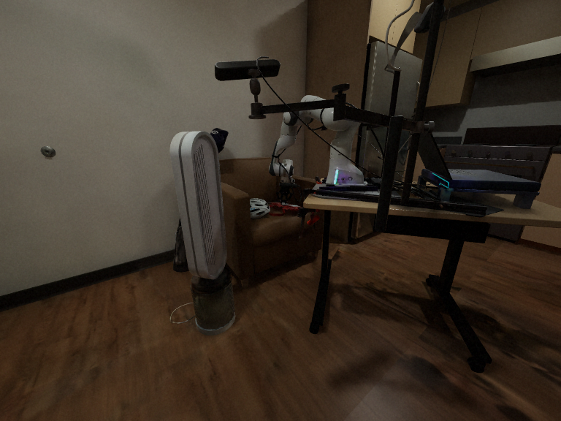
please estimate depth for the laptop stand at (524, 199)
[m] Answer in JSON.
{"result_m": 0.82}
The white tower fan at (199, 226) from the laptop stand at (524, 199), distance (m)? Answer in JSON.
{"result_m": 1.31}
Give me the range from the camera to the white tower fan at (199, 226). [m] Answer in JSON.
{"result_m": 0.95}
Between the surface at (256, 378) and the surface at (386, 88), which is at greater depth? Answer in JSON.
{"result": "surface at (386, 88)"}
